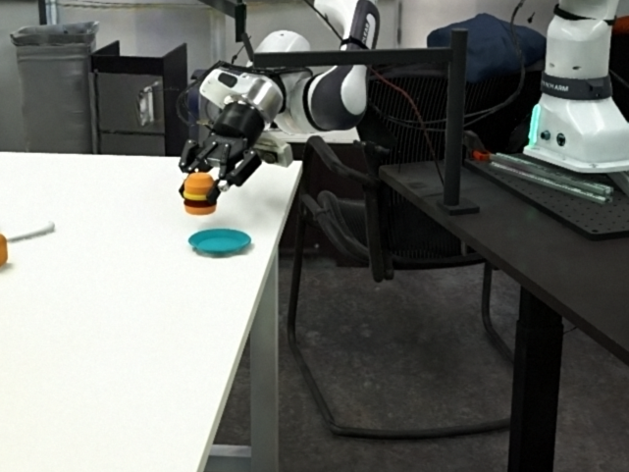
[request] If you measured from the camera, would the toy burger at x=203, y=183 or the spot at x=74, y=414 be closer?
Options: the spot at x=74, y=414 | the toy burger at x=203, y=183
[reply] the spot at x=74, y=414
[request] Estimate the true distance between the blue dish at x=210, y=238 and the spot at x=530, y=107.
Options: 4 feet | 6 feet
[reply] 4 feet
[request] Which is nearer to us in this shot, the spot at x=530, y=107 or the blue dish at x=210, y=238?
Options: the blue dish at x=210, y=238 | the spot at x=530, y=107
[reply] the blue dish at x=210, y=238
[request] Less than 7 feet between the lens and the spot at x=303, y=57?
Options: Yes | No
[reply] Yes
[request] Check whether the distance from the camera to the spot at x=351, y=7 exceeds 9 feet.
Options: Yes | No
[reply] No
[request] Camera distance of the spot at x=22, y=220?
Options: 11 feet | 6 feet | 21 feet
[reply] 6 feet
